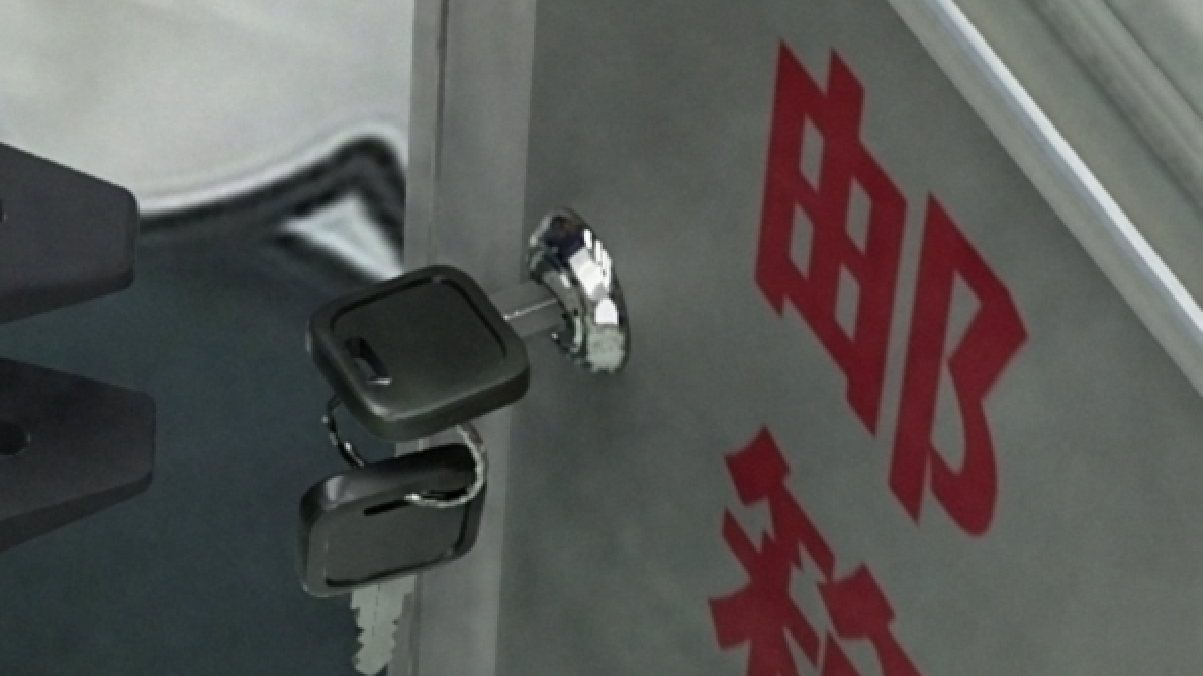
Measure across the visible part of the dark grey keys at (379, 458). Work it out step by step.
Real size ≈ 4.3 cm
Endpoints: (322, 596), (459, 269)
Size in pixels = sqrt((459 - 322)^2 + (596 - 269)^2) = 355 px
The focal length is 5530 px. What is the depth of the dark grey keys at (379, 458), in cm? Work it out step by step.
Distance = focal length * real size / size in pixels = 5530 * 4.3 / 355 = 67.0 cm
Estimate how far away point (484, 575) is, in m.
0.707
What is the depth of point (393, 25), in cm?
87.4
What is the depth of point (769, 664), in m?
0.631
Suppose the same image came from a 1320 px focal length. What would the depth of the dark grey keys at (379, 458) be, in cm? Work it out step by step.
Distance = focal length * real size / size in pixels = 1320 * 4.3 / 355 = 16.0 cm
